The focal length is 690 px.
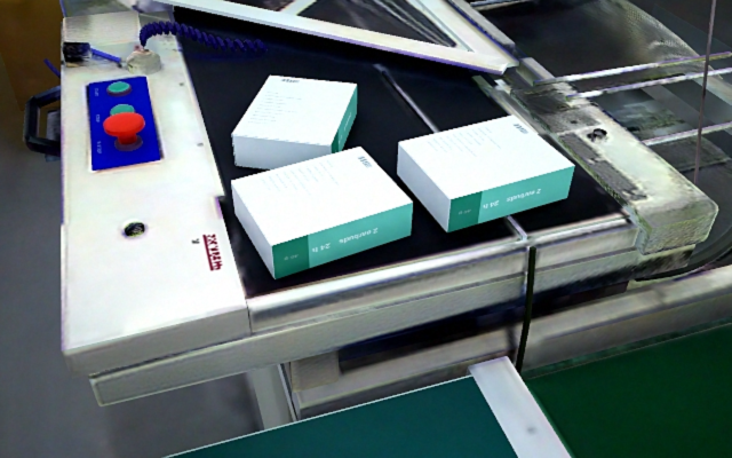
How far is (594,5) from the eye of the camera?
1039mm

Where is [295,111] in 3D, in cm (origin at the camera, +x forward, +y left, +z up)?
(69.5, 7.1, 11.8)

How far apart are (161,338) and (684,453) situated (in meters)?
0.407

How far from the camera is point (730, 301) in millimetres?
738

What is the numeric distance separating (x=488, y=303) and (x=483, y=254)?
0.053 meters

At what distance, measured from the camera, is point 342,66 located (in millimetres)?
859

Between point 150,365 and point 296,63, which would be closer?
point 150,365

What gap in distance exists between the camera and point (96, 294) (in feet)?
1.758

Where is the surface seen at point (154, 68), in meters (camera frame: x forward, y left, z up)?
(0.828, 0.253, 0.193)

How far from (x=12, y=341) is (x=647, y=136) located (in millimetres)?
1431

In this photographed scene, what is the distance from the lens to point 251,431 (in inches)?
56.04

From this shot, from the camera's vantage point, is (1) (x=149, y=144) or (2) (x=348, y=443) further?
(1) (x=149, y=144)

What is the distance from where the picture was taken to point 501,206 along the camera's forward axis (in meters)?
0.604

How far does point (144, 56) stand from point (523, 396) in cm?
58.2

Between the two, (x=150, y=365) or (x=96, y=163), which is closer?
(x=150, y=365)

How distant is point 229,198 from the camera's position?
2.107 feet

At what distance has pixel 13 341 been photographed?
160.4 centimetres

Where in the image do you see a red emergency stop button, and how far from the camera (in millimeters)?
(127,126), 677 millimeters
